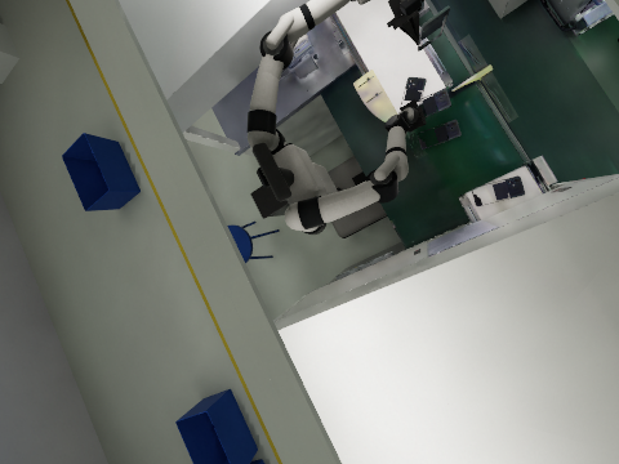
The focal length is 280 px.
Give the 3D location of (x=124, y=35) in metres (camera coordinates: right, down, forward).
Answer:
(-0.352, -0.375, 0.538)

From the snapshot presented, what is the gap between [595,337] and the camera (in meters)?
0.634

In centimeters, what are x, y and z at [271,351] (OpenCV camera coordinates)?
(-6.4, 20.0, 48.3)

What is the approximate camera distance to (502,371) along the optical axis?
2.316 feet

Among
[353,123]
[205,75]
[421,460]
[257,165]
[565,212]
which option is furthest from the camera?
[257,165]

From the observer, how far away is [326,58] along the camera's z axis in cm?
137.7

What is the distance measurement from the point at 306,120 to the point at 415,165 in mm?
718

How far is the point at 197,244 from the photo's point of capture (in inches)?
20.45

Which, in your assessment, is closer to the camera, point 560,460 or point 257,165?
point 560,460

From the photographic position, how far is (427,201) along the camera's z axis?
1.300 metres

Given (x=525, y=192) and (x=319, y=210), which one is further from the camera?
(x=525, y=192)

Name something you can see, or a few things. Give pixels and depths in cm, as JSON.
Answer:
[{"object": "cream slotted guide plate", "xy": [370, 90], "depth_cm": 123.1}]

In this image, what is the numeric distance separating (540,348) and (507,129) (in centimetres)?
89.7

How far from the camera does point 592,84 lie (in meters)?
1.053

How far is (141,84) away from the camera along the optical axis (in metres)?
0.534

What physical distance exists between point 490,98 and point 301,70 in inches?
33.58

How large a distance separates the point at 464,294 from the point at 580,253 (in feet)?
0.836

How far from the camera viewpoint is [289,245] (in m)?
2.410
